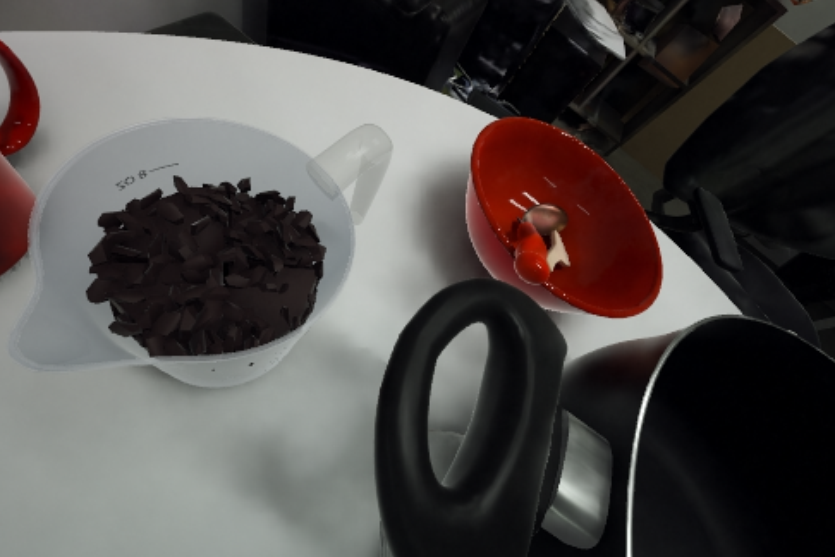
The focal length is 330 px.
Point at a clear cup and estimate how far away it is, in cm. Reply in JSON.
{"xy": [57, 222], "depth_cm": 8.9}
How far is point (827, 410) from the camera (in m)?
0.171
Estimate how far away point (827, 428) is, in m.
0.176
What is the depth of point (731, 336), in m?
0.158
